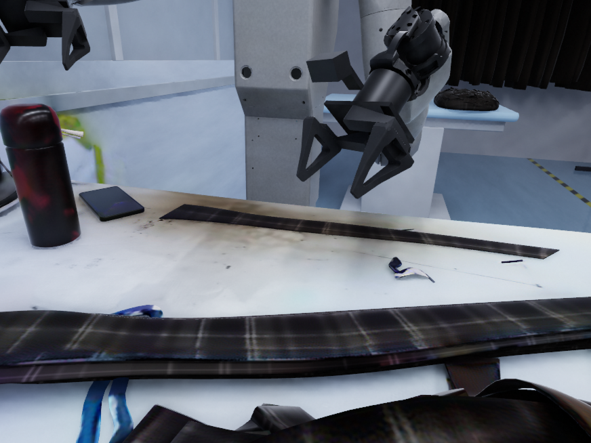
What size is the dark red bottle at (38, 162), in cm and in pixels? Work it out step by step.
Physical size ≈ 20.4 cm
Endpoints: (23, 103), (61, 245)
Apparent size = √((61 − 23)² + (245 − 103)²) = 147 px
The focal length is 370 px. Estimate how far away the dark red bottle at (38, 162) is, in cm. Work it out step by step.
Depth = focal length × physical size ÷ apparent size = 370 × 20.4 ÷ 147 = 51.3 cm
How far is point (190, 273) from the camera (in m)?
0.491
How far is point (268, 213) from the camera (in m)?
0.682
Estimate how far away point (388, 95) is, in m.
0.432
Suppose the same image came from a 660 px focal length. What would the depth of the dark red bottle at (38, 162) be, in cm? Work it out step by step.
Depth = focal length × physical size ÷ apparent size = 660 × 20.4 ÷ 147 = 91.6 cm
